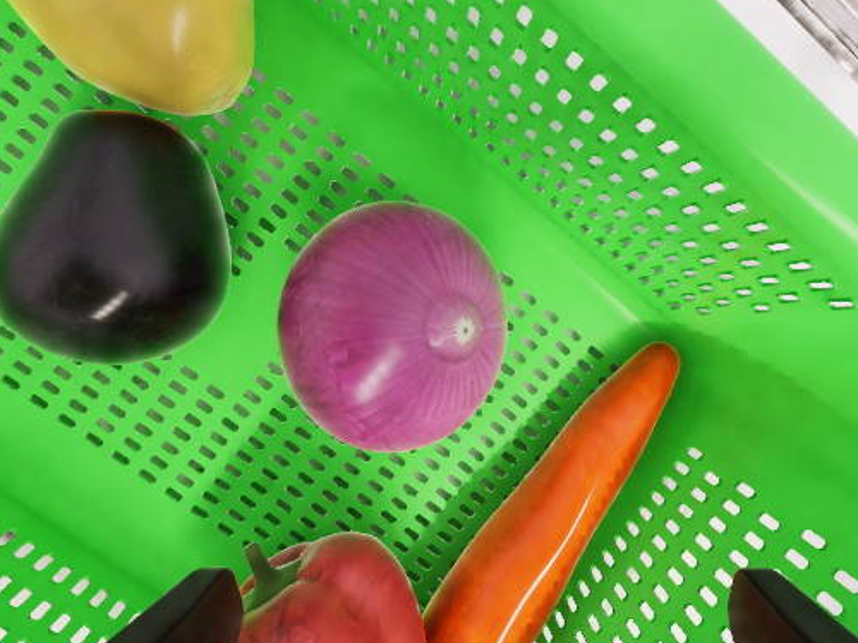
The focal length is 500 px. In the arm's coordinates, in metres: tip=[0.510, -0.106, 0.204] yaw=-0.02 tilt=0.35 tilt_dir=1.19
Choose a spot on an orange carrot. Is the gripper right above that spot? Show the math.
Orange carrot: at (620, 422)
Spot straight below the gripper: (444, 416)
Error right in the image ≈ 0.060 m
Error up in the image ≈ 0.003 m
Image right, in the arm's axes = (cos(yaw), sin(yaw)) = (cos(-0.02), sin(-0.02)) = (1.000, -0.020)
Image up, in the arm's axes = (-sin(yaw), cos(yaw)) = (0.020, 1.000)
Move = error right * image right + error up * image up = 0.060 * (1.000, -0.020) + 0.003 * (0.020, 1.000) = (0.060, 0.002) m
New position = tip + move = (0.510, -0.106) + (0.060, 0.002) = (0.570, -0.104) m
Distance to move = sqrt(0.060^2 + 0.002^2) = 0.060 m
Lined up (within 0.02 m)? 0.060 >= 0.02, so no
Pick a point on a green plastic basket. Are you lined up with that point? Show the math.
Green plastic basket: at (839, 393)
Spot straight below the gripper: (444, 416)
Error right in the image ≈ 0.107 m
Error up in the image ≈ 0.022 m
Image right, in the arm's axes = (cos(yaw), sin(yaw)) = (cos(-0.02), sin(-0.02)) = (1.000, -0.020)
Image up, in the arm's axes = (-sin(yaw), cos(yaw)) = (0.020, 1.000)
Move = error right * image right + error up * image up = 0.107 * (1.000, -0.020) + 0.022 * (0.020, 1.000) = (0.107, 0.020) m
New position = tip + move = (0.510, -0.106) + (0.107, 0.020) = (0.617, -0.086) m
Distance to move = sqrt(0.107^2 + 0.020^2) = 0.109 m
Lined up (within 0.02 m)? 0.109 >= 0.02, so no
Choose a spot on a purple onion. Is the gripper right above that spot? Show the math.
Purple onion: at (359, 295)
Spot straight below the gripper: (444, 416)
Error right in the image ≈ -0.025 m
Error up in the image ≈ 0.052 m
Image right, in the arm's axes = (cos(yaw), sin(yaw)) = (cos(-0.02), sin(-0.02)) = (1.000, -0.020)
Image up, in the arm's axes = (-sin(yaw), cos(yaw)) = (0.020, 1.000)
Move = error right * image right + error up * image up = -0.025 * (1.000, -0.020) + 0.052 * (0.020, 1.000) = (-0.024, 0.052) m
New position = tip + move = (0.510, -0.106) + (-0.024, 0.052) = (0.486, -0.054) m
Distance to move = sqrt((-0.024)^2 + 0.052^2) = 0.057 m
Lined up (within 0.02 m)? 0.057 >= 0.02, so no
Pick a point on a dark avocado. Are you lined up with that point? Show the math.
Dark avocado: at (76, 261)
Spot straight below the gripper: (444, 416)
Error right in the image ≈ -0.094 m
Error up in the image ≈ 0.061 m
Image right, in the arm's axes = (cos(yaw), sin(yaw)) = (cos(-0.02), sin(-0.02)) = (1.000, -0.020)
Image up, in the arm's axes = (-sin(yaw), cos(yaw)) = (0.020, 1.000)
Move = error right * image right + error up * image up = -0.094 * (1.000, -0.020) + 0.061 * (0.020, 1.000) = (-0.093, 0.063) m
New position = tip + move = (0.510, -0.106) + (-0.093, 0.063) = (0.417, -0.043) m
Distance to move = sqrt((-0.093)^2 + 0.063^2) = 0.112 m
Lined up (within 0.02 m)? 0.112 >= 0.02, so no
